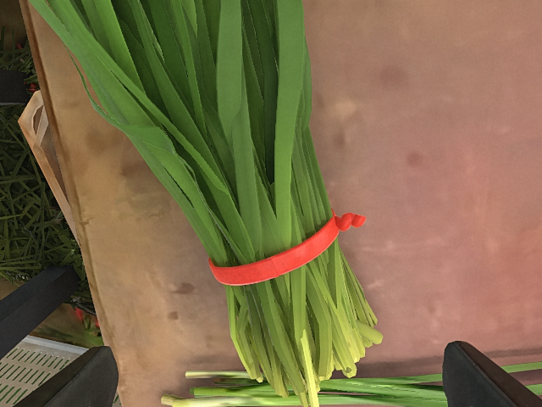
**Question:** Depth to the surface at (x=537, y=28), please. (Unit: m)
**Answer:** 0.192 metres

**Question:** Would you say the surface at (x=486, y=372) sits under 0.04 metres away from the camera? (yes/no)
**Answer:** no

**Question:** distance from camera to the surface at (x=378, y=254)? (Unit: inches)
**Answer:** 9.1 inches

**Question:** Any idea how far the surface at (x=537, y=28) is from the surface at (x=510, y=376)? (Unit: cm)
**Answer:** 20.3 centimetres

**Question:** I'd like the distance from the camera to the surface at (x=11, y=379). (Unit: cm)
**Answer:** 58.8 centimetres

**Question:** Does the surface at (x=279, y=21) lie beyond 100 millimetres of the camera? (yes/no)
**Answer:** yes

